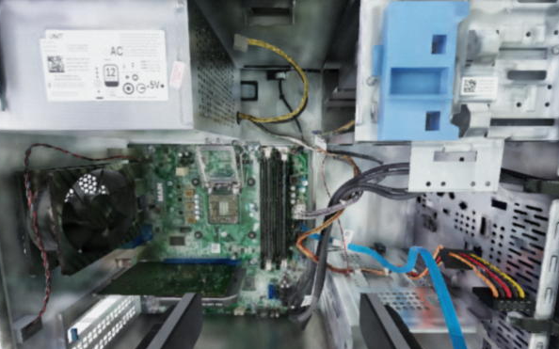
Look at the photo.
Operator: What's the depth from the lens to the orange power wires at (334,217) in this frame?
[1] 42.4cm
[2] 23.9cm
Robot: [2] 23.9cm
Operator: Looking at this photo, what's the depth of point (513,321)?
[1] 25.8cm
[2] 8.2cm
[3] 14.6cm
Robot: [3] 14.6cm
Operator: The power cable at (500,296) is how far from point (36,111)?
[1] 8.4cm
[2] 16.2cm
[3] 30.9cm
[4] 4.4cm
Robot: [3] 30.9cm
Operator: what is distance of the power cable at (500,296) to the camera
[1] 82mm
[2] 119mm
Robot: [2] 119mm
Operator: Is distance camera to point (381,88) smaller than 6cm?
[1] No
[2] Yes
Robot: [1] No
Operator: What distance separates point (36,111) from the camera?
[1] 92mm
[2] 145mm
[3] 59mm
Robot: [2] 145mm
